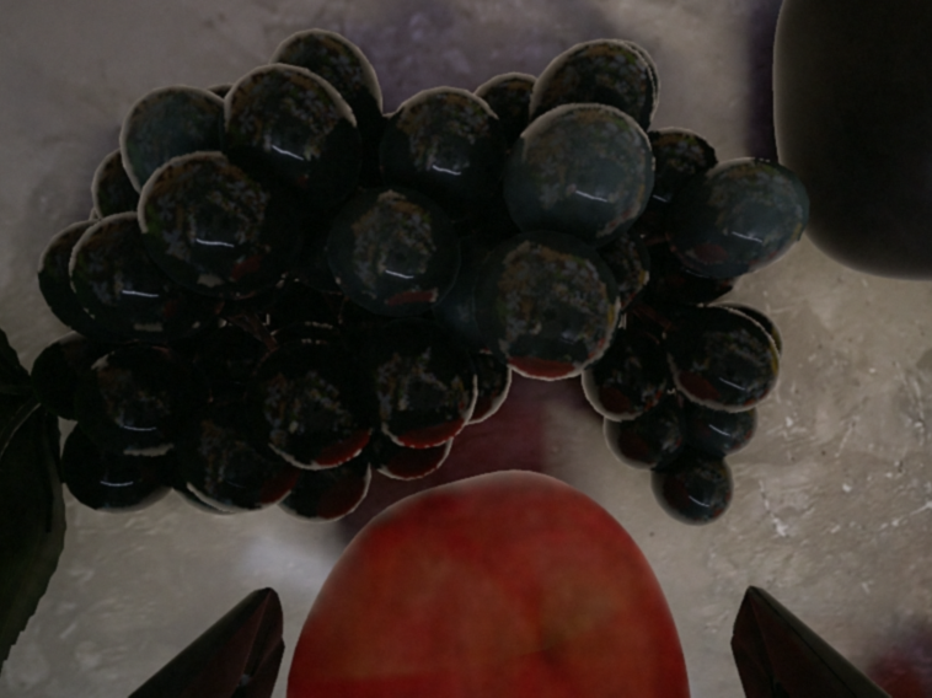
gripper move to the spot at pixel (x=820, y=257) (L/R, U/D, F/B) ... right by 0.086 m, up by 0.058 m and forward by 0.064 m
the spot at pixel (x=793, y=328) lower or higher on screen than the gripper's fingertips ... higher
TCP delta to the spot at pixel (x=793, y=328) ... right by 0.079 m, up by 0.040 m and forward by 0.058 m
